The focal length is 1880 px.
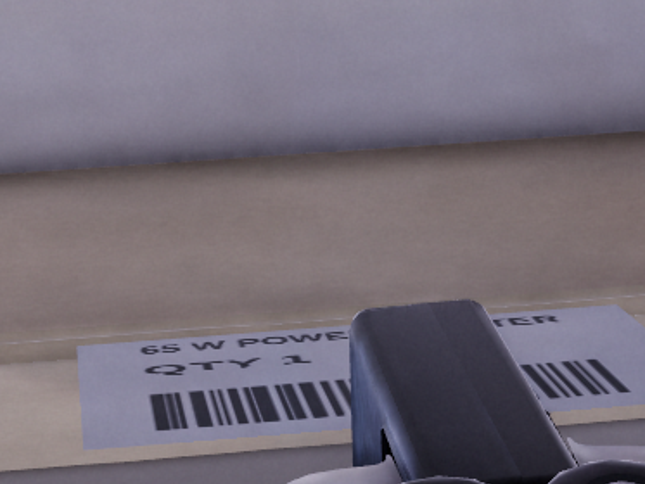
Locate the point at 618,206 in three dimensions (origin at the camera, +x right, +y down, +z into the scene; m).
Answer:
(0.046, -0.005, 0.296)

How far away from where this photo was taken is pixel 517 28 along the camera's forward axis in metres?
0.29

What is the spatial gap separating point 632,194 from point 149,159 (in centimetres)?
7.7

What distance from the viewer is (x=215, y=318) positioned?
272mm

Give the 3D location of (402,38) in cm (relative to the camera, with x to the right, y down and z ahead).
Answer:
(1.2, -3.1, 29.3)

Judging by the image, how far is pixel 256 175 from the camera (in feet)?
0.99

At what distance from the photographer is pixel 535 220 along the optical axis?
29.3cm

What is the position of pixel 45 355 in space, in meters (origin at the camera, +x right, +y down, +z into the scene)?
(-0.039, 0.016, 0.260)

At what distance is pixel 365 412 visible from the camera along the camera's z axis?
0.539 feet

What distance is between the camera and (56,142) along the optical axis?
0.30 m

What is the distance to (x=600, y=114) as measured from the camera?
1.020 ft

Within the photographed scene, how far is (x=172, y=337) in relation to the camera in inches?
10.40

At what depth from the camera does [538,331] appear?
257 mm
